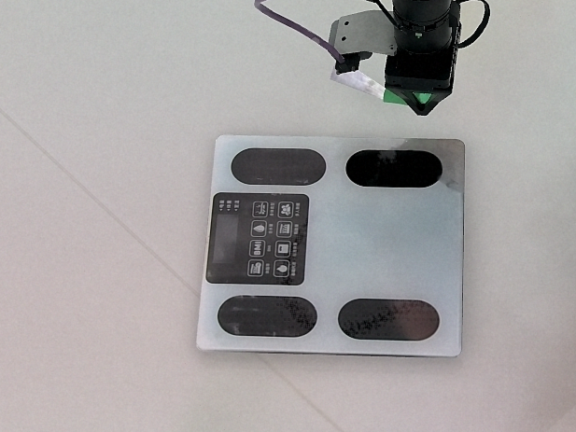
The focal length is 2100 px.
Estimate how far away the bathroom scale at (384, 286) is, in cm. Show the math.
Physical span ~ 26.1 cm
Edges: (205, 242), (463, 249)
Span in pixels = sqrt((463 - 205)**2 + (249 - 242)**2) = 258 px
Distance = focal length * physical span / span in pixels = 2100 * 26.1 / 258 = 212.4 cm
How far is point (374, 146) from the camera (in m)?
2.191
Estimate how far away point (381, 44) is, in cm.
209.5
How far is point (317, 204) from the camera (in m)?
2.155
